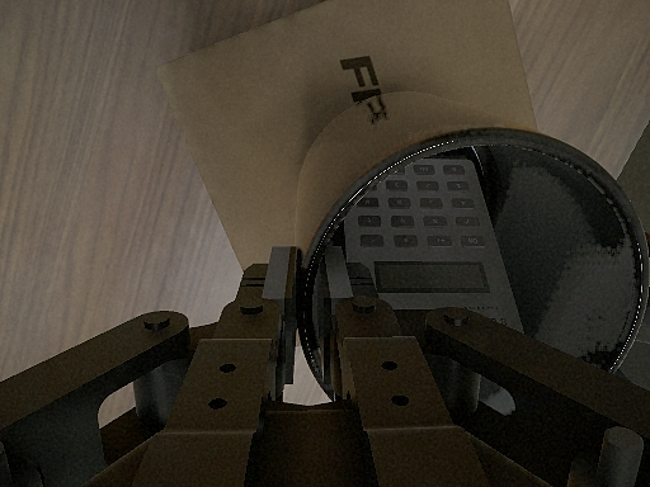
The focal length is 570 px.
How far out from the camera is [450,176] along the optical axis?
0.225m

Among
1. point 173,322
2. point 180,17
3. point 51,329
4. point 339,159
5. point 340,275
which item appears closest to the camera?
point 173,322

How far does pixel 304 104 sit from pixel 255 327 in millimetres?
159

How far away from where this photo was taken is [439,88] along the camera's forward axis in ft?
0.815

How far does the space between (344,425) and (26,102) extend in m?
0.320

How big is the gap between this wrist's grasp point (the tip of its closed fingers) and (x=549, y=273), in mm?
89

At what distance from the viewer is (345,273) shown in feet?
0.451

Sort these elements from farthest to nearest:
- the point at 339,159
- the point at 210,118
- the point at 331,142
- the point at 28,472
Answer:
the point at 210,118, the point at 331,142, the point at 339,159, the point at 28,472

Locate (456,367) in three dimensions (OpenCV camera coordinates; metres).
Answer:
(0.025, 0.024, 0.109)

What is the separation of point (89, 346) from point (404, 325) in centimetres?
6.2

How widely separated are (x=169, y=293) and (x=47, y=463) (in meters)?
0.287

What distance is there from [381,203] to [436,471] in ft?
0.513

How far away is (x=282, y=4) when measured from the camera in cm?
31.8

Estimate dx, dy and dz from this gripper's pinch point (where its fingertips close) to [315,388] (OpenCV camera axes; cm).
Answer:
(-0.2, 9.0, 24.1)

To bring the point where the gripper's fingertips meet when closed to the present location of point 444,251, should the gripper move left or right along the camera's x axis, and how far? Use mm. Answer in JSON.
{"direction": "right", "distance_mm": 47}

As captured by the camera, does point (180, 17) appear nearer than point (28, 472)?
No

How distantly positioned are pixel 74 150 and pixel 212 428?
12.09 inches

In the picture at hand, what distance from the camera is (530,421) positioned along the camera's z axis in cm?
9.5

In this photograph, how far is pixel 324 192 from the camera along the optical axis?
0.150 m

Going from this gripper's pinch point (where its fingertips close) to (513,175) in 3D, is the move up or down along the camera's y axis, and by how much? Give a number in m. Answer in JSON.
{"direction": "up", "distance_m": 0.038}

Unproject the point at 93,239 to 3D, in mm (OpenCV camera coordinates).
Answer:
(-145, -3, 355)

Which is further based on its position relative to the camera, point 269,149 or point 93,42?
point 93,42

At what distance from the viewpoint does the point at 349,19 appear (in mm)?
239

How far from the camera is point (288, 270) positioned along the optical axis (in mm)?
139

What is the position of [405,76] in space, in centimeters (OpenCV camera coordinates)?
(3.5, -7.3, 24.6)

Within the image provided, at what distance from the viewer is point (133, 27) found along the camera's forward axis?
0.318 metres
